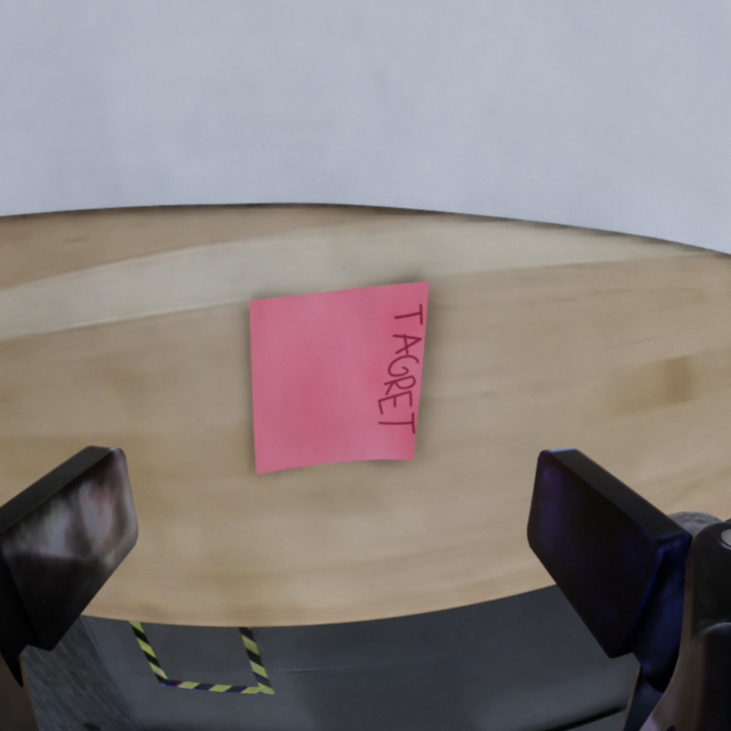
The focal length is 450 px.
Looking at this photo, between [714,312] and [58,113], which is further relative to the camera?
[714,312]

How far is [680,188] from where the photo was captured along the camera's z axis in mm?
179

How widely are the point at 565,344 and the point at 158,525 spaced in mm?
218

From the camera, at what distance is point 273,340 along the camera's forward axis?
0.610 feet

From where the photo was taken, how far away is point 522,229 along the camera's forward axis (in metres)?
0.185

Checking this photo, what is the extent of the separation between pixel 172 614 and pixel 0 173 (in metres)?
0.257

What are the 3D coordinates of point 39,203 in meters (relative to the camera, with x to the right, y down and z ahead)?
(-0.155, -0.075, 0.166)

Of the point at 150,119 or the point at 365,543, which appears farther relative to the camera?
the point at 365,543

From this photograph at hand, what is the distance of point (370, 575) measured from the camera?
214 millimetres

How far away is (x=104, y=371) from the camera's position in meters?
0.187

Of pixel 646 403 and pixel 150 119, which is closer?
pixel 150 119

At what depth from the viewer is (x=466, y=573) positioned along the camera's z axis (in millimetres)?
217

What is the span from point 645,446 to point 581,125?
16.6 cm

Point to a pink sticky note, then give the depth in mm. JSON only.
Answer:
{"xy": [365, 382], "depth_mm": 192}

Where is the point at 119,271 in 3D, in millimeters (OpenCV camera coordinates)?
(-111, -41, 179)

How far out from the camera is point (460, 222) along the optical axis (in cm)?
18.3

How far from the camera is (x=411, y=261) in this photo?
185mm

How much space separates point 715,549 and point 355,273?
165mm
